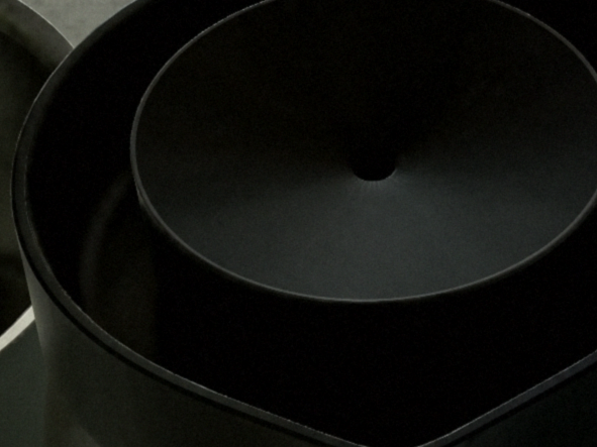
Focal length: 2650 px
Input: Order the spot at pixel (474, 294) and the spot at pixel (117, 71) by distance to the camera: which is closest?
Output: Looking at the spot at pixel (474, 294) and the spot at pixel (117, 71), what sits nearer the lens is the spot at pixel (474, 294).
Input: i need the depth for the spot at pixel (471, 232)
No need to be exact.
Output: The distance from the camera to the spot at pixel (471, 232) is 47 centimeters.
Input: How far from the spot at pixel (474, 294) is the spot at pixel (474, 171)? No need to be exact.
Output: The spot at pixel (474, 171) and the spot at pixel (474, 294) sit about 3 centimeters from each other.
